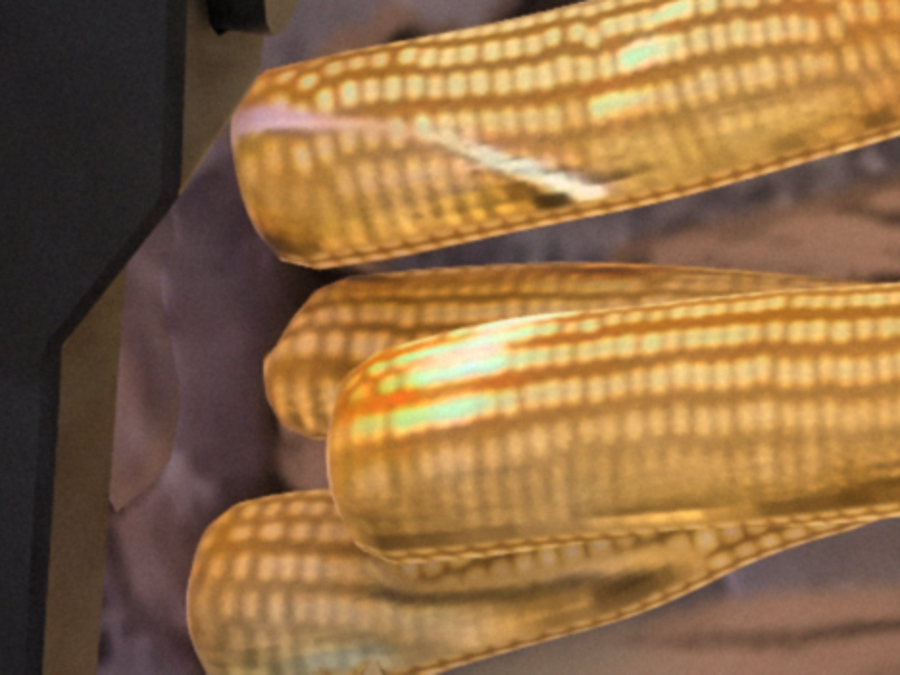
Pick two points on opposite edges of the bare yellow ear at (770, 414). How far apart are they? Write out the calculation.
Real size ~ 5.2 cm
Endpoints: (758, 292), (781, 526)
Apparent size = sqrt((781 - 758)**2 + (526 - 292)**2) = 235 px
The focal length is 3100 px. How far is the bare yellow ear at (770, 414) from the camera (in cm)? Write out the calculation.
Distance = focal length * real size / apparent size = 3100 * 5.2 / 235 = 68.6 cm
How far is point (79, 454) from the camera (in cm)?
41.9
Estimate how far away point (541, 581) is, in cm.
71.0
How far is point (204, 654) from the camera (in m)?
0.733
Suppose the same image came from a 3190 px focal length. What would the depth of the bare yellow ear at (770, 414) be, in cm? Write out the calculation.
Distance = focal length * real size / apparent size = 3190 * 5.2 / 235 = 70.6 cm
